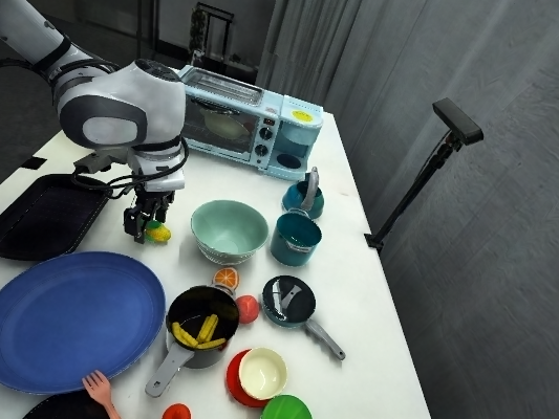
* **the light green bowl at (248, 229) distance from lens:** 30.5 inches
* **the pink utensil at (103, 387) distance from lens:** 18.1 inches
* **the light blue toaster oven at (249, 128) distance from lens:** 36.7 inches
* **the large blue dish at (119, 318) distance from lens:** 22.5 inches
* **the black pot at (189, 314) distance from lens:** 23.9 inches
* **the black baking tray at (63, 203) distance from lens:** 28.9 inches
